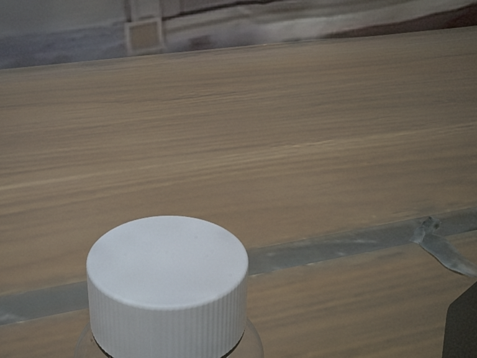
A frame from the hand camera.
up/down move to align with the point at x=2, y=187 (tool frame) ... 0.054 m down
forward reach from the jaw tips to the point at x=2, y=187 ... 0.253 m
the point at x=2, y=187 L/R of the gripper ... left
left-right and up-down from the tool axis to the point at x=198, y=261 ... 0.004 m to the right, then 0.014 m down
